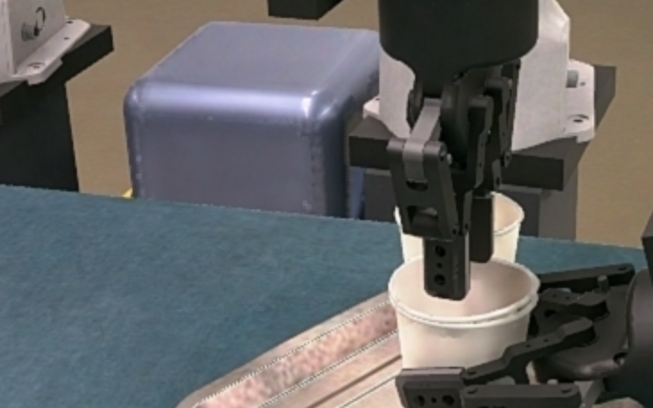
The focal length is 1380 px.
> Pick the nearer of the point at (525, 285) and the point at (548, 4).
The point at (525, 285)
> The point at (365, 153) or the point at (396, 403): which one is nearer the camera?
The point at (396, 403)
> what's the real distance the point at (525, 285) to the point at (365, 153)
38.3 cm
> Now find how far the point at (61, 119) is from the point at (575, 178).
50.0 cm
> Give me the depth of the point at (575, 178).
116.9 cm
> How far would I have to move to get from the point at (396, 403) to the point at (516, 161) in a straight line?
31.1 cm
